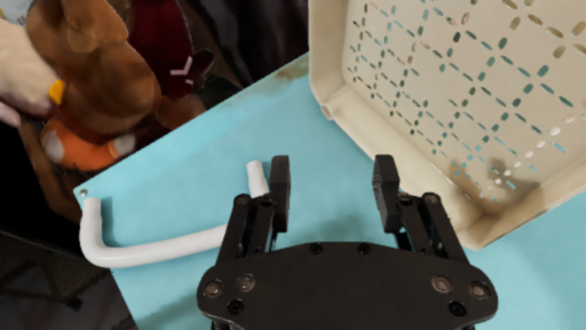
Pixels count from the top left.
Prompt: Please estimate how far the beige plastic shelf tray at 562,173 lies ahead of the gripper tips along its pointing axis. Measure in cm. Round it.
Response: about 7 centimeters

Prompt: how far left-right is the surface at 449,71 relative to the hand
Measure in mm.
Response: right 105 millimeters

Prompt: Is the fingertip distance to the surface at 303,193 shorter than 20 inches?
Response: yes

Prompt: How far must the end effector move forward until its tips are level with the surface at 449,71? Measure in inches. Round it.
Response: about 6 inches

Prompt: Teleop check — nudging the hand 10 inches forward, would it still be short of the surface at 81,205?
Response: no

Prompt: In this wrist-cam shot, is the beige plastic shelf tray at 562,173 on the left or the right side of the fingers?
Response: right

